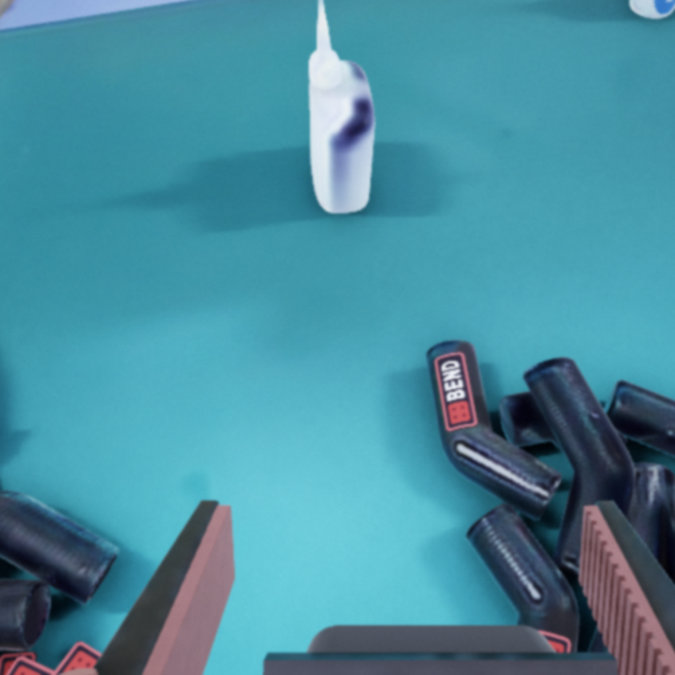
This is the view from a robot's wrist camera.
1. Less than 22 cm between the lens and the white glue bottle @ [334, 173]?
no
2. What is the distance between the camera and the spot at [279, 266]? Measure in centimetres. No need to be exact.
about 38 cm
3. What is the direct line distance between the spot at [279, 266] and the white glue bottle @ [334, 173]? Measure in centimetres. No need to be exact.
about 5 cm
4. Estimate the distance between the camera and the spot at [607, 289]. Measure in centimetres. No need to be exact.
about 36 cm
5. How far does the camera sit from the spot at [148, 283]? Measure in centimetres. No need to be exact.
about 38 cm
